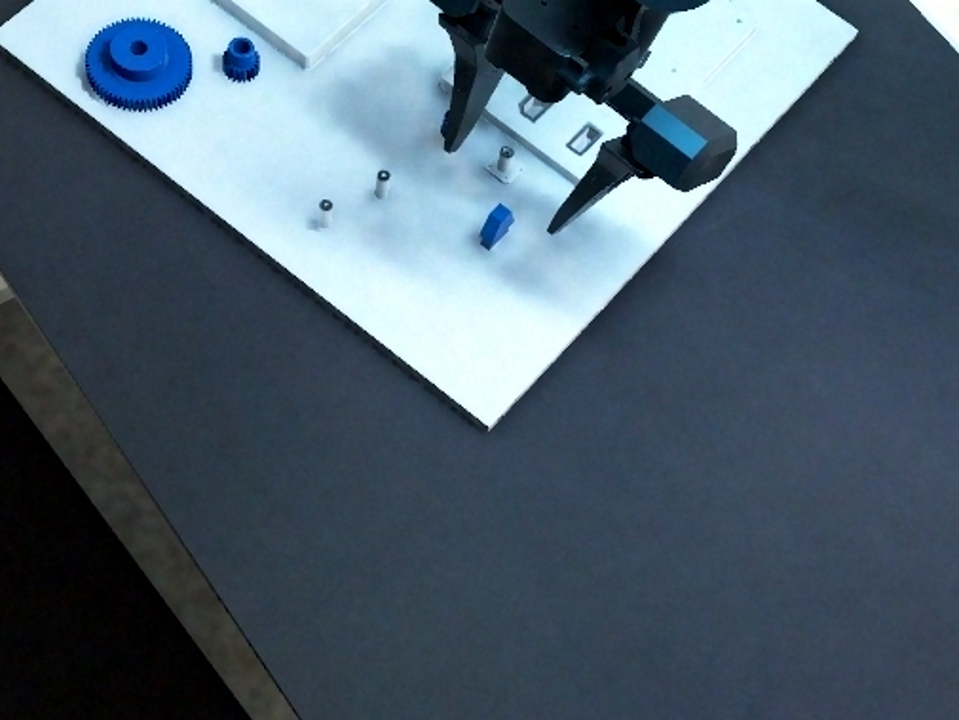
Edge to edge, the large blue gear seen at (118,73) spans 0.063 m.
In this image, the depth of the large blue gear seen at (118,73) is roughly 1.007 m.
